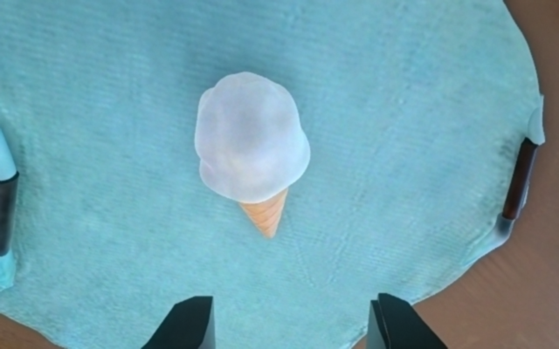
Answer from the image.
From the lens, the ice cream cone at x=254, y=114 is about 14.0 cm away.
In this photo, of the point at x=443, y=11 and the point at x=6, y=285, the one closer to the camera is the point at x=443, y=11.
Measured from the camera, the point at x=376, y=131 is 18.6 cm away.
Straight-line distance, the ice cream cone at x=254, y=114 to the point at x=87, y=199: 11.5 cm.
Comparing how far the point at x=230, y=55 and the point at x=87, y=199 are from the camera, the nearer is the point at x=230, y=55.
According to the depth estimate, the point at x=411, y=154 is 19.2 cm from the camera.
